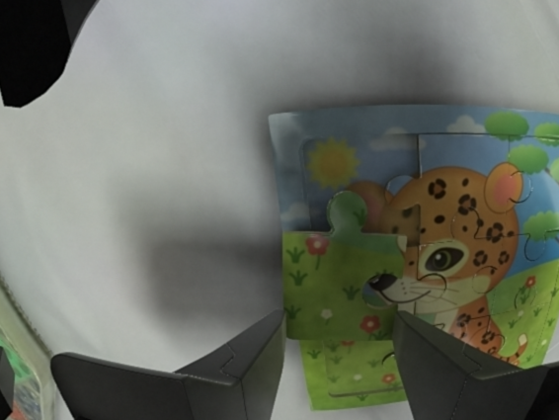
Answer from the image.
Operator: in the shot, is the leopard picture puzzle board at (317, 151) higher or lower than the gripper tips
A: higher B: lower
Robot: A
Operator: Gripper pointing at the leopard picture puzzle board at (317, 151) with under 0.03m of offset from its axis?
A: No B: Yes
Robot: A
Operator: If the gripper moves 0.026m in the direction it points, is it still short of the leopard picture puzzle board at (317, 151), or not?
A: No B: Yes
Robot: A
